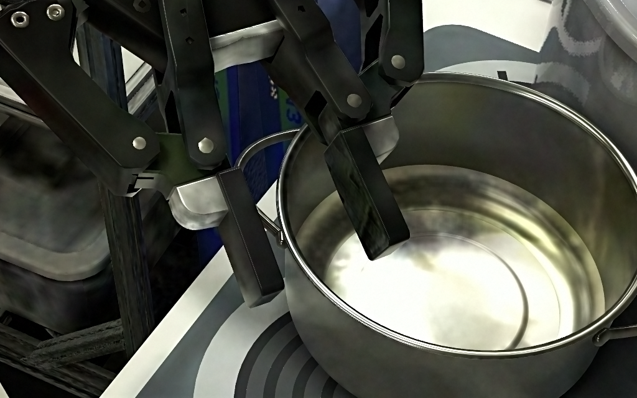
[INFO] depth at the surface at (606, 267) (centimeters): 37.2
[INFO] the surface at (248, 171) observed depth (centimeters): 151.0
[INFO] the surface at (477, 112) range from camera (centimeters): 38.9
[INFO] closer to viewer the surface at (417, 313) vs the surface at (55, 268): surface at (417, 313)
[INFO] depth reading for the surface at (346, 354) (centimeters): 33.1
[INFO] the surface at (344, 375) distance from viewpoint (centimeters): 34.0
